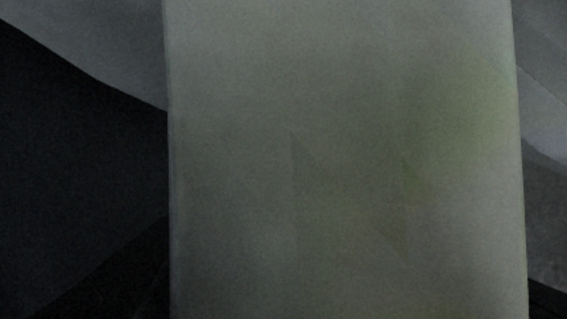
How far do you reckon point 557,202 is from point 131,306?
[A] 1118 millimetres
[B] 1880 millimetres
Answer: [A] 1118 millimetres
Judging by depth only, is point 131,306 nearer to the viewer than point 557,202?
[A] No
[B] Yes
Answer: [B] Yes
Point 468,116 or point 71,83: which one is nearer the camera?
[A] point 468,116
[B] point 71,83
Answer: [A] point 468,116
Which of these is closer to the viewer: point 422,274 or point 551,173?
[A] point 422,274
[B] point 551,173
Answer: [A] point 422,274
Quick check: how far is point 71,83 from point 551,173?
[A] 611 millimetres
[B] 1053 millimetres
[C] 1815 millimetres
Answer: [B] 1053 millimetres
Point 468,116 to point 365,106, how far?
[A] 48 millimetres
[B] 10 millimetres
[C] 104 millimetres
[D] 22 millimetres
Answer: [B] 10 millimetres
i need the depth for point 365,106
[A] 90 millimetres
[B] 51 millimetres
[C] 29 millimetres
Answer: [B] 51 millimetres
